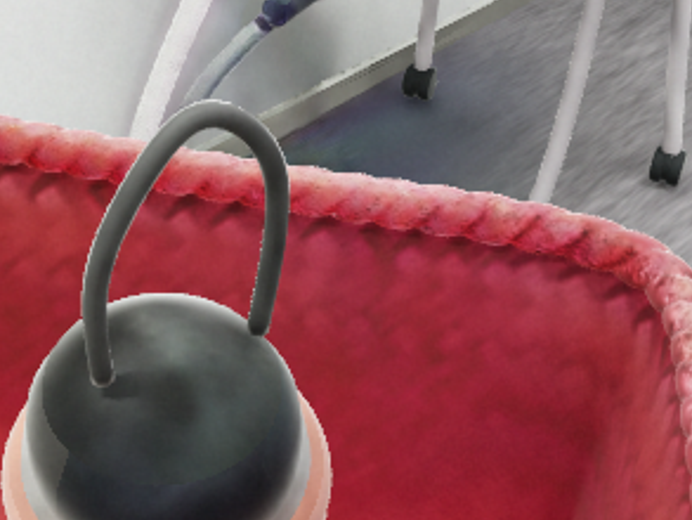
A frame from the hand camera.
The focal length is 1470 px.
1. Tell me the distance from the camera to the broom at (x=119, y=488). I need it in centimeters.
Around 10.4 centimetres.
2. Need depth of the spot at (x=128, y=362) from the camera. I need it in centimeters.
Around 10.5 centimetres.
3. how far away is the spot at (x=41, y=79) from the camera in this shot
I need it in centimeters.
Around 196.5 centimetres.
4. Checking: how far is the spot at (x=12, y=24) from my camera right now? I need it in centimeters.
Around 188.2 centimetres.
5. What's the length of the vector from the broom at (x=119, y=488) to the spot at (x=322, y=452)? I need it in centimeters.
Around 2.1 centimetres.
